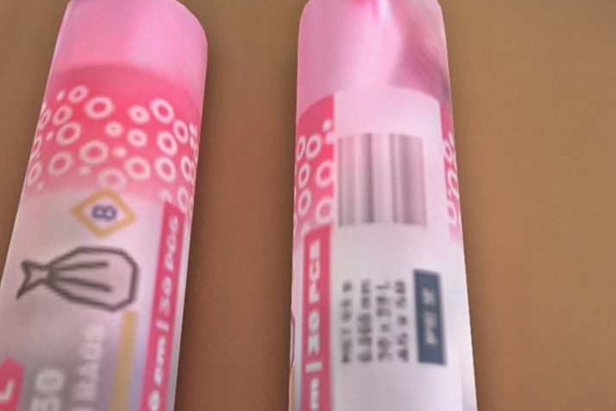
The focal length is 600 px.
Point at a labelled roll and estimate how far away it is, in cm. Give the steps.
Pixel: (398, 290)
Endpoints: (291, 289), (466, 289)
Size in the image = 466 − 291 = 175 px
Real size ≈ 2.8 cm
Depth = focal length × real size ÷ size in the image = 600 × 2.8 ÷ 175 = 9.6 cm
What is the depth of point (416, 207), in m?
0.093
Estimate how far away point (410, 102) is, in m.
0.100
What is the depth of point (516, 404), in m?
0.108
